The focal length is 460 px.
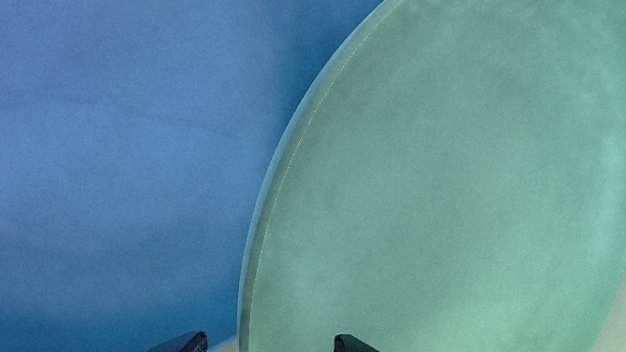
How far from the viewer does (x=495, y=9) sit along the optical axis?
0.492 feet

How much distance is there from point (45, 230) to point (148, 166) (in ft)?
0.120

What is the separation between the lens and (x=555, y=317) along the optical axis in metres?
0.214

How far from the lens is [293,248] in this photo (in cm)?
12.8

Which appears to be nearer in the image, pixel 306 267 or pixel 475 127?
pixel 306 267

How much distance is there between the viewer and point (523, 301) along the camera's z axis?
0.211 metres

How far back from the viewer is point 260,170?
0.523 ft

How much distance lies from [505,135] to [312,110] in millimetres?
109

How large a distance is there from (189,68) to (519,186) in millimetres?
136

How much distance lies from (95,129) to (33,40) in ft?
0.102

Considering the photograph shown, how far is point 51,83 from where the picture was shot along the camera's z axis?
0.440ft

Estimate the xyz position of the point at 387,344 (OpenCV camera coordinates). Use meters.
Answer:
(0.026, 0.059, 0.164)

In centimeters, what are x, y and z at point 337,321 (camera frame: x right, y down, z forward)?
(0.8, 4.6, 14.6)

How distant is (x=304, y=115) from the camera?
9.3 cm

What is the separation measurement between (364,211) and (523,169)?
8.3cm

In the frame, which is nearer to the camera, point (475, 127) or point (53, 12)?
point (53, 12)

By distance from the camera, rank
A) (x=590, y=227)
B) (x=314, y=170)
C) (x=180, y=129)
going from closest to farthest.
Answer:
(x=314, y=170)
(x=180, y=129)
(x=590, y=227)

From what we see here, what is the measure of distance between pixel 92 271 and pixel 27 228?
0.023m

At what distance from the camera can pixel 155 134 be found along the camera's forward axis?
0.480 ft

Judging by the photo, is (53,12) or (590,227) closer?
(53,12)

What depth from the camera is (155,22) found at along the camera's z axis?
0.143 meters

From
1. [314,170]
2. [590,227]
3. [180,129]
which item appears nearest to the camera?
[314,170]

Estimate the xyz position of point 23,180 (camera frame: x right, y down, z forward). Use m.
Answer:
(-0.088, 0.001, 0.134)
